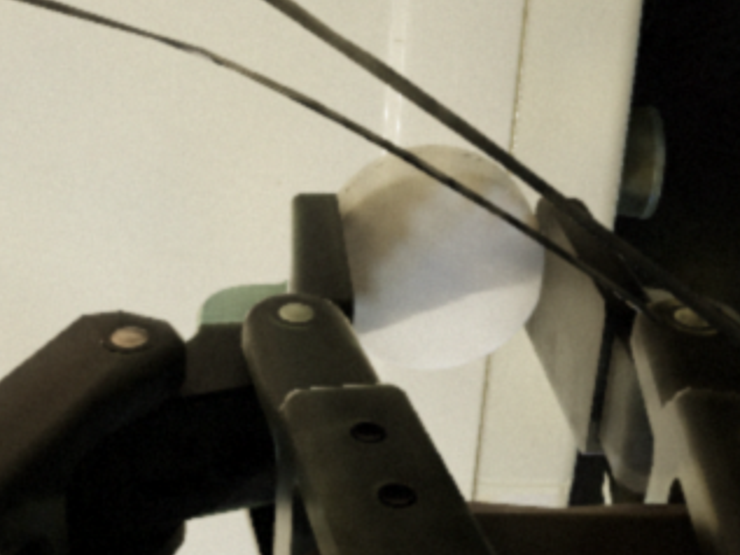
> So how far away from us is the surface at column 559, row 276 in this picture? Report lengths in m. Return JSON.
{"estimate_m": 0.159}
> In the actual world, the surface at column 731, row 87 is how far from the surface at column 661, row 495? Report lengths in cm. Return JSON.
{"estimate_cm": 148.2}
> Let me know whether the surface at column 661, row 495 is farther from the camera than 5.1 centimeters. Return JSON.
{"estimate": true}
